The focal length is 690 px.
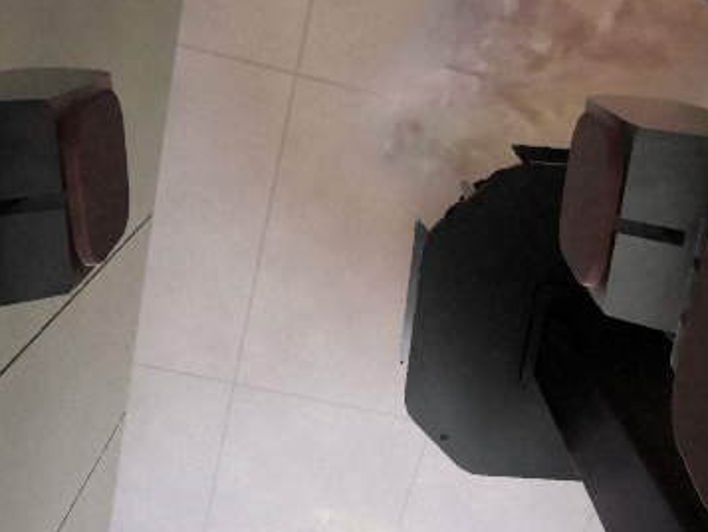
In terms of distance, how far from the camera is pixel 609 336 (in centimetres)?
87.5

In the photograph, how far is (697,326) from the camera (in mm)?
77

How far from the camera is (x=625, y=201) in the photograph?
0.112 metres

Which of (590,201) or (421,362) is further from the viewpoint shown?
(421,362)

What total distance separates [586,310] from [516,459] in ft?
0.992

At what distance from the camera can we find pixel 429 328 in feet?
3.341

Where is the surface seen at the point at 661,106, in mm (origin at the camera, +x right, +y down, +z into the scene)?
(61, -32, 134)

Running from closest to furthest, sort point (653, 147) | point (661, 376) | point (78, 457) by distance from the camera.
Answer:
point (653, 147)
point (661, 376)
point (78, 457)

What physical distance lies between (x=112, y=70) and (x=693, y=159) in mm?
764

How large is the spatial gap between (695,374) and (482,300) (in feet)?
3.075

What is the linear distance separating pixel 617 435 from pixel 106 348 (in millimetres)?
711

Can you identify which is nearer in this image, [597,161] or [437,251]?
[597,161]

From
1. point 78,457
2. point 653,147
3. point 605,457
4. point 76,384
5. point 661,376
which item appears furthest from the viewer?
point 78,457

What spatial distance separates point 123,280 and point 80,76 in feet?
3.096

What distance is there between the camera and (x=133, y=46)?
827mm

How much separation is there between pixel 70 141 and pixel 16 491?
780 mm

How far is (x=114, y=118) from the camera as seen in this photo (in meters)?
0.135

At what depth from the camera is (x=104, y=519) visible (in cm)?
128.6

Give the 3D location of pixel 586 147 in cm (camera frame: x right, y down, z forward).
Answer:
(4.4, -2.2, 12.9)

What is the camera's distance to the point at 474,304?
1.003 meters

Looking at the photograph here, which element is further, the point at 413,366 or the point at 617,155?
the point at 413,366

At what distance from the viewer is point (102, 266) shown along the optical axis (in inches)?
35.79

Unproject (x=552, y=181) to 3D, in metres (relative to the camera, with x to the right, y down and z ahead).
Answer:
(0.273, -0.116, 0.934)
